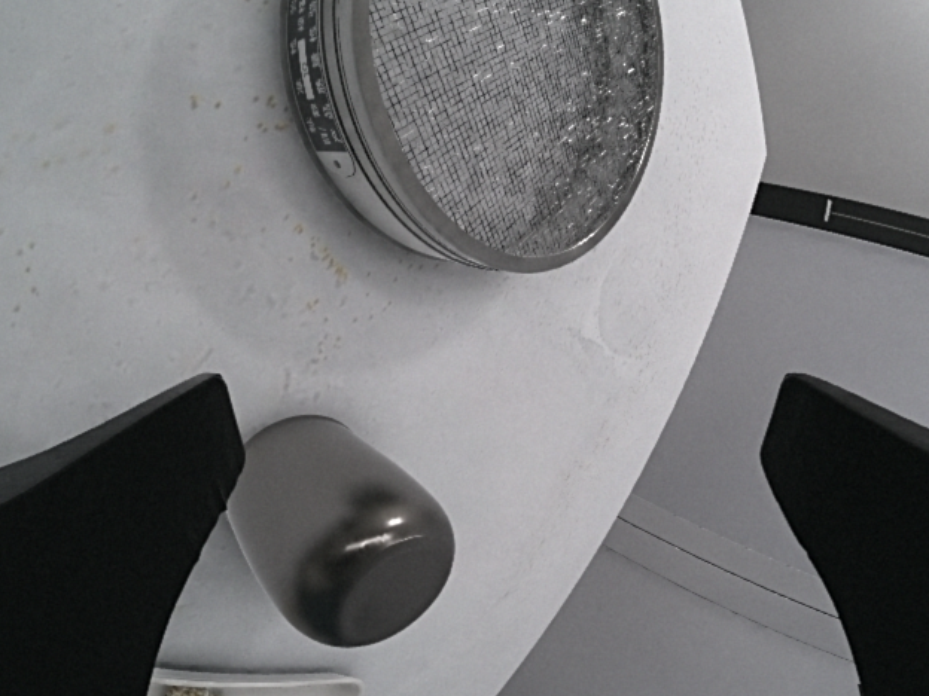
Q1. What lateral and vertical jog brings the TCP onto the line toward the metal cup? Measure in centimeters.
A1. Left: 5.7 cm; down: 5.9 cm.

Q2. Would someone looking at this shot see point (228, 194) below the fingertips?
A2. No.

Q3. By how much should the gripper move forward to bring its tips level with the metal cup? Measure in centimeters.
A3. ~2.3 cm.

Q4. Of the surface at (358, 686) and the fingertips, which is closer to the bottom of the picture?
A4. The surface at (358, 686).

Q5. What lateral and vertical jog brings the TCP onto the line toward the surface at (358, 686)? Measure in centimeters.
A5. Left: 8.5 cm; down: 26.3 cm.

